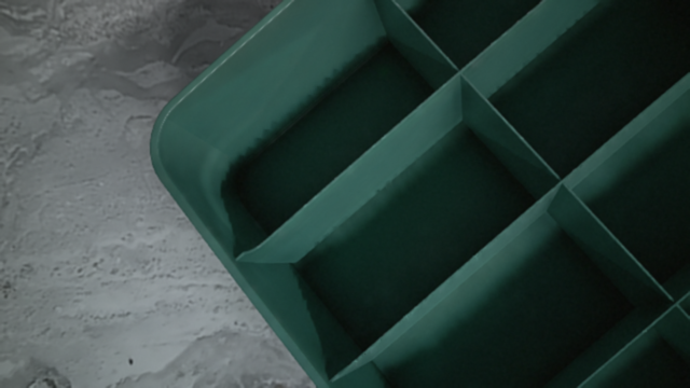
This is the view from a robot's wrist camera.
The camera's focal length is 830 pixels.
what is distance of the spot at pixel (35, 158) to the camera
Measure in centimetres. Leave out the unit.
41.8
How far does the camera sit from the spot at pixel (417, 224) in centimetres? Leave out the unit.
38.5
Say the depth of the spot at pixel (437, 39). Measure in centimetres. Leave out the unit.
39.7
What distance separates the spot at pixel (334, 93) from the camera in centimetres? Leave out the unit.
40.0
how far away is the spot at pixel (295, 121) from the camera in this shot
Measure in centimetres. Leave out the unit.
40.0
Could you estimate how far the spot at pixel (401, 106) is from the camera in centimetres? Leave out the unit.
39.5
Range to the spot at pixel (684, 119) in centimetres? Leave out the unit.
37.5
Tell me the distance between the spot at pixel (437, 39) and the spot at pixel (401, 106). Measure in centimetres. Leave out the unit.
3.7
